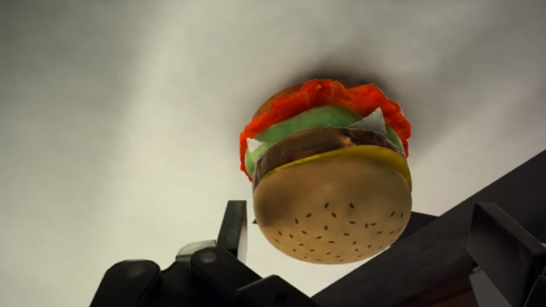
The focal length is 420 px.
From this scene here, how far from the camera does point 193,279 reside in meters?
0.111

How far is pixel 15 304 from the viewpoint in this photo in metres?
0.421

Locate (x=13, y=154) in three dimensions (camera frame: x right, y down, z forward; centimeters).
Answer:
(-13.6, 0.1, 21.8)

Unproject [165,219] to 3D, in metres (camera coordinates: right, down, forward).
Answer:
(-0.072, 0.044, 0.277)

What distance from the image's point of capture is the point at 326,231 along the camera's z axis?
15.1 centimetres

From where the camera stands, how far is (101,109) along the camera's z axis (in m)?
0.191

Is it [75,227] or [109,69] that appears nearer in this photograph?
[109,69]

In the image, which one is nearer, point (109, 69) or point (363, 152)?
point (363, 152)

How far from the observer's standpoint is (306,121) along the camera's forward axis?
0.536ft

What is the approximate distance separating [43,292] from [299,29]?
14.63 inches

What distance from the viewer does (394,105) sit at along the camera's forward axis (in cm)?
16.9

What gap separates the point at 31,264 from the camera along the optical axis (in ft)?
1.110

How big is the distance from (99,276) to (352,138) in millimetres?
296

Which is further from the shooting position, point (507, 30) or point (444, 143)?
point (444, 143)

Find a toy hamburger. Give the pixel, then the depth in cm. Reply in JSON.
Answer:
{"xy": [346, 205], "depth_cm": 14.5}

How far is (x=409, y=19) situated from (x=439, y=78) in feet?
0.118

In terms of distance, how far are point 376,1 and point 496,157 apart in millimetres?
125

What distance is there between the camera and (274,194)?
0.504ft
